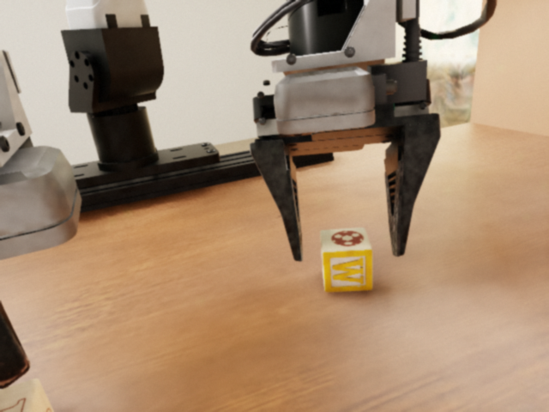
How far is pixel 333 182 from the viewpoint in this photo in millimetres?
421

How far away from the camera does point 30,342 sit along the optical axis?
0.745ft

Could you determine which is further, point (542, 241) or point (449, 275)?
point (542, 241)

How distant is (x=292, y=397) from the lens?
0.174 metres

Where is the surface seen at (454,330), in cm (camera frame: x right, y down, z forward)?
(9.5, 6.6, 20.2)

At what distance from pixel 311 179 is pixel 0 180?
356 mm

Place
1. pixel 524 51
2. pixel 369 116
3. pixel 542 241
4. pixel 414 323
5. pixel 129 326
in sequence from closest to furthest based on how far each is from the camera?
pixel 369 116, pixel 414 323, pixel 129 326, pixel 542 241, pixel 524 51

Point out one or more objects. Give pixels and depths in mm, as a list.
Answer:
- alphabet block (354, 273): 234 mm

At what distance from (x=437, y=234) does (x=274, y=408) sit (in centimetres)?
19.0

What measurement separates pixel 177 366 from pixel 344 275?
0.108 m

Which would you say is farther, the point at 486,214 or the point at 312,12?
the point at 486,214

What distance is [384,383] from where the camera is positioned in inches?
6.92

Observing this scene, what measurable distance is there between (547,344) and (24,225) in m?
0.227

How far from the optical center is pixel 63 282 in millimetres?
286

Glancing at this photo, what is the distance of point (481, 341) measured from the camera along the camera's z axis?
193 millimetres

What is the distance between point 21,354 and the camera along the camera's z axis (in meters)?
0.175

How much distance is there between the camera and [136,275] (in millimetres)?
284

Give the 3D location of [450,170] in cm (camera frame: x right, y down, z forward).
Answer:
(19.4, -3.9, 41.8)
